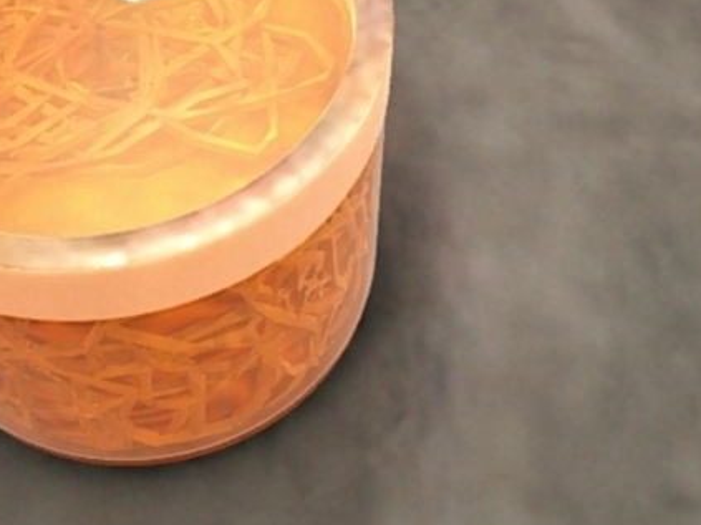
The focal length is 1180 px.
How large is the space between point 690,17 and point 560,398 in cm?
9.3

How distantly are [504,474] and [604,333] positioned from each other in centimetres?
3.2

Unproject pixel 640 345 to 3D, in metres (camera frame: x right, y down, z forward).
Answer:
(0.050, 0.014, 0.204)

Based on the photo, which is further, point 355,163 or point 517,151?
point 517,151

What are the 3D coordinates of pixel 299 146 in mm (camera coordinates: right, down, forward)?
(-6, -14, 144)

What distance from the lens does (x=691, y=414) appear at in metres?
0.197

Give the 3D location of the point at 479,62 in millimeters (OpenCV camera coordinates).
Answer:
(26, -40, 236)

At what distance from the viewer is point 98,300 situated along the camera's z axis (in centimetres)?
14.1

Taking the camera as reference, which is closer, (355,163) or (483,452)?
(355,163)

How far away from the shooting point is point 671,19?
0.796 feet

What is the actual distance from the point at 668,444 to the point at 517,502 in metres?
0.027

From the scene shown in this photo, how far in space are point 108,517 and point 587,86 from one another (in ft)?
0.403

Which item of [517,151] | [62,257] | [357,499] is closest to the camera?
[62,257]

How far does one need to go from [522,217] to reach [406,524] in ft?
0.204

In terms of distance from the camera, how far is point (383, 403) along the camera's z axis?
7.77 inches

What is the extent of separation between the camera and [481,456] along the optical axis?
193 mm

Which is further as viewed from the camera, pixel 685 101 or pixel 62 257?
pixel 685 101

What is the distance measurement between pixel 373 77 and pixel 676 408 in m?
0.085

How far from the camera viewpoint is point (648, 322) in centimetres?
20.6

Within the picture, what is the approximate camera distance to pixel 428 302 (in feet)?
0.680

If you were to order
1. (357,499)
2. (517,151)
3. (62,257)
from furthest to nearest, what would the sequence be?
(517,151) → (357,499) → (62,257)

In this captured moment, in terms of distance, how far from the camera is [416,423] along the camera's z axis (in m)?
0.196

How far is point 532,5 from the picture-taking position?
24.4cm
